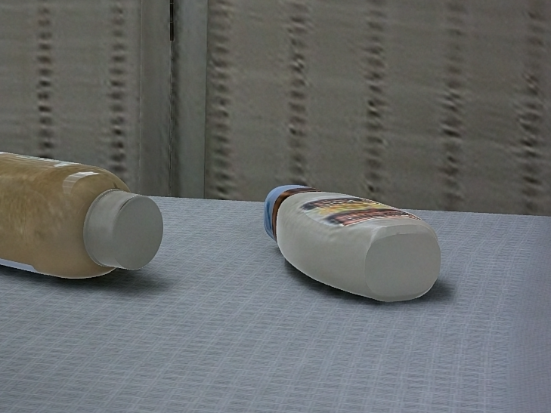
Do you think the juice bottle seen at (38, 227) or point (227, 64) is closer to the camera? The juice bottle seen at (38, 227).
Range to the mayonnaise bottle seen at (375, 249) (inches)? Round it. Approx. 27 inches.
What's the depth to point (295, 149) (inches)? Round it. Approx. 45 inches.
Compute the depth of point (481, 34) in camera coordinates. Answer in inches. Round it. Approx. 45 inches.
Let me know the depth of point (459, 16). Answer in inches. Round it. Approx. 44 inches.
